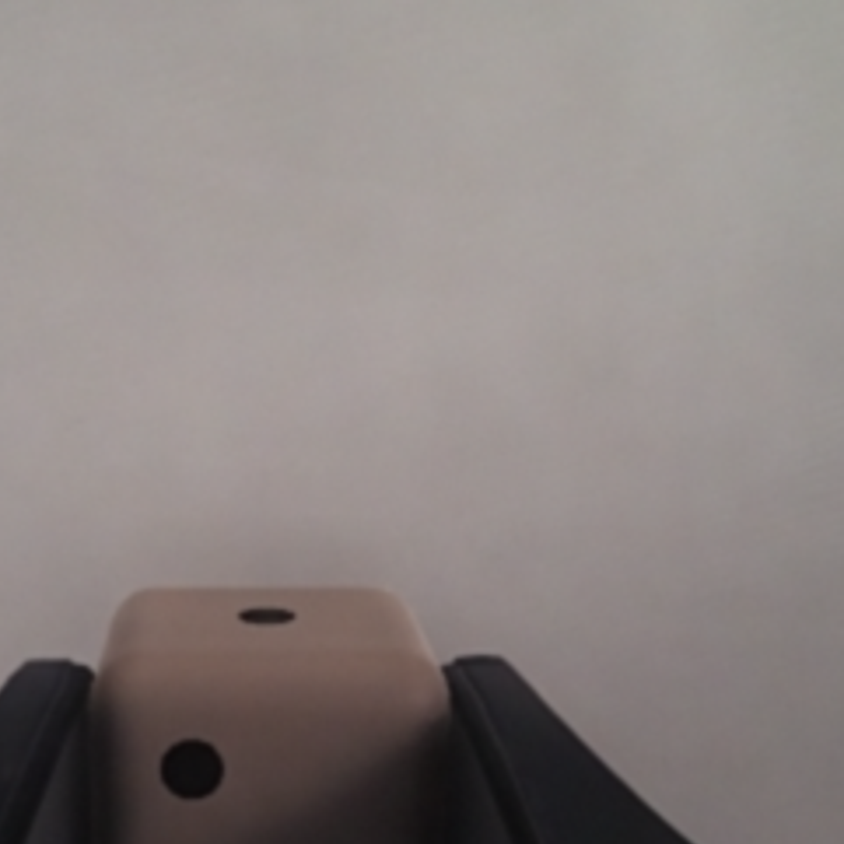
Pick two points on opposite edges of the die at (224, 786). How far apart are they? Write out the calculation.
Actual span ~ 2.9 cm
Endpoints: (91, 786), (448, 786)
Apparent span = 448 - 91 = 357 px
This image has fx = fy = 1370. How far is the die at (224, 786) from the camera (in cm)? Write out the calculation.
Depth = focal length * actual span / apparent span = 1370 * 2.9 / 357 = 11.1 cm
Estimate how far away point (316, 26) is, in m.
0.172
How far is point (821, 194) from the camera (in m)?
0.178
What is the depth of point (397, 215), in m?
0.177
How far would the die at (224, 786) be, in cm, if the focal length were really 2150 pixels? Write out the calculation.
Depth = focal length * actual span / apparent span = 2150 * 2.9 / 357 = 17.5 cm
